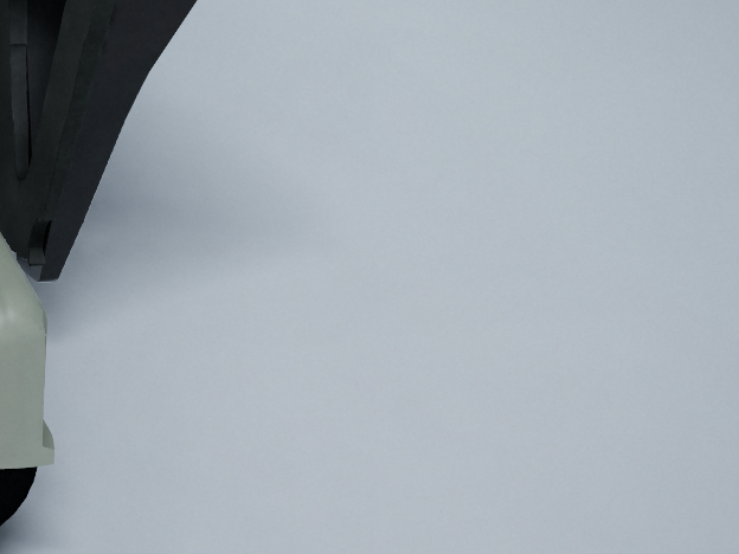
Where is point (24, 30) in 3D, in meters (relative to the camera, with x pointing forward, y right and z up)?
(0.410, -0.048, 0.035)

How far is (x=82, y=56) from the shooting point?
1.251 ft

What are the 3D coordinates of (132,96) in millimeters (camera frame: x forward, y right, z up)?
(389, -31, 24)

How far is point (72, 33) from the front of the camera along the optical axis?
384mm

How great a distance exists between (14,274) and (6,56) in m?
0.07

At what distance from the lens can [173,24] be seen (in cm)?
38.4

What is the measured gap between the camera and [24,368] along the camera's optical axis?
0.34 m

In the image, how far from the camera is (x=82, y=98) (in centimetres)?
38.6

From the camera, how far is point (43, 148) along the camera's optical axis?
0.40 m

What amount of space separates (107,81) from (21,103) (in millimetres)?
27

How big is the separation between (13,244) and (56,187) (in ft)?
0.06

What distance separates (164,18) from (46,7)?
0.04m

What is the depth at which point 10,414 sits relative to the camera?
347mm

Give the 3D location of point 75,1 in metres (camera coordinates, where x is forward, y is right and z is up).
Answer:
(0.384, -0.039, 0.036)

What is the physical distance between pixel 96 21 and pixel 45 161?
25mm

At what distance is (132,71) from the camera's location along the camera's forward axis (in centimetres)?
38.6

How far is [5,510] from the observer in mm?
355
